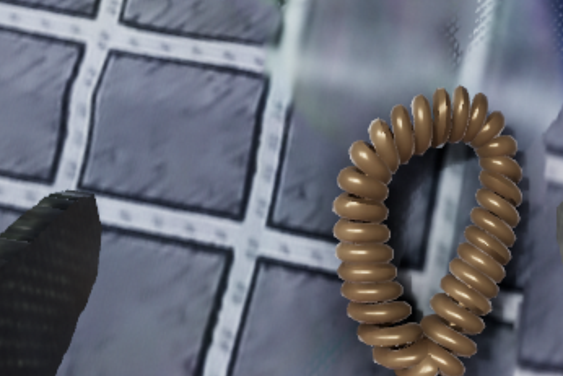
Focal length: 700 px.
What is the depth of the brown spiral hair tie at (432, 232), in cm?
14.0
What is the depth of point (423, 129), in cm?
13.7
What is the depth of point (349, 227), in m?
0.139
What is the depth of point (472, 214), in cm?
14.4
